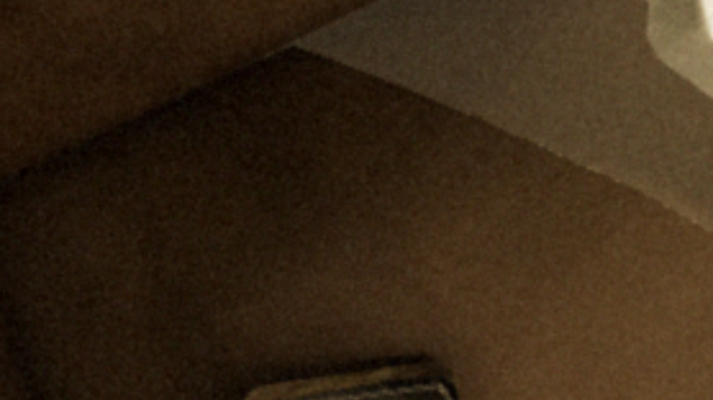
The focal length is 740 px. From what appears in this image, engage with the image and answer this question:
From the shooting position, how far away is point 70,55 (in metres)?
0.100

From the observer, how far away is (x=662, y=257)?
146 mm

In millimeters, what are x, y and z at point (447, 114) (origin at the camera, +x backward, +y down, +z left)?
(-148, -17, -18)

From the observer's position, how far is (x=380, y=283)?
153 mm

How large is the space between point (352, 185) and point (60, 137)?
0.057 metres

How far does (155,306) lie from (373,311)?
0.047m

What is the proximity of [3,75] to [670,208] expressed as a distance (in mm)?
118

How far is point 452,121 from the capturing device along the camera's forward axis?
0.148m

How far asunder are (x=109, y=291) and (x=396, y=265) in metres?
0.062

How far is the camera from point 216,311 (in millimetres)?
157

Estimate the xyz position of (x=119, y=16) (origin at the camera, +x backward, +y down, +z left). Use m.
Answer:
(-0.092, -0.022, 0.029)

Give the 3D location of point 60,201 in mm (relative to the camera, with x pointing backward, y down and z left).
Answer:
(-158, 1, 63)

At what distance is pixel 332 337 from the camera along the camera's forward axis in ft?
0.507

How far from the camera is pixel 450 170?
0.149 m

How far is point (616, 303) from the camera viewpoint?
0.485 ft

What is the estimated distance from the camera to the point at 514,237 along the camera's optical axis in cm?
14.9
